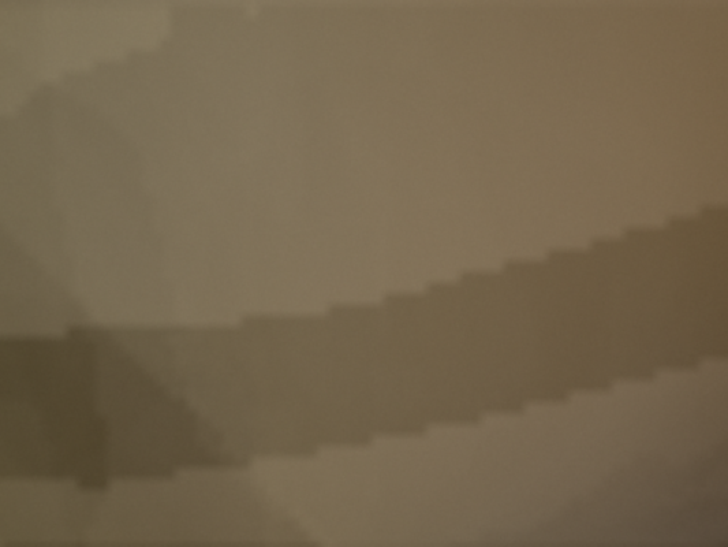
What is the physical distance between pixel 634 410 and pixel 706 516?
1.7 centimetres

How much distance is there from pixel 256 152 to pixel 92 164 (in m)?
0.015

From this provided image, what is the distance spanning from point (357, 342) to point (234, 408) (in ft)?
0.048

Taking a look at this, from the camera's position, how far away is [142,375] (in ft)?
0.265

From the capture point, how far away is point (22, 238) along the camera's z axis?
75 mm

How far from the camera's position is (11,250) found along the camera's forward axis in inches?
2.97

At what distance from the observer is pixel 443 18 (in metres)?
0.069

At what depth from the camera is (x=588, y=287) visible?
0.258ft

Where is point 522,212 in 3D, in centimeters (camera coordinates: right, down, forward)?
(1.5, -0.6, 7.6)

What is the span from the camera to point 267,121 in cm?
7.2

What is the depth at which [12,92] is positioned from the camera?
70 mm

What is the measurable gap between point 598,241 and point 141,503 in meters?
0.055

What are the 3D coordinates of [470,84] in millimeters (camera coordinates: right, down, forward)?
(9, -17, 71)

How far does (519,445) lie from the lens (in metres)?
0.085

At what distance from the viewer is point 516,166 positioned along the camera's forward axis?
7.4cm

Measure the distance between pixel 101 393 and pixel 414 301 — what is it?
33 millimetres

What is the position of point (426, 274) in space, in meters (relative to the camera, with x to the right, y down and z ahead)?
(0.006, 0.000, 0.078)

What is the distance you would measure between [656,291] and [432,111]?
2.9 cm
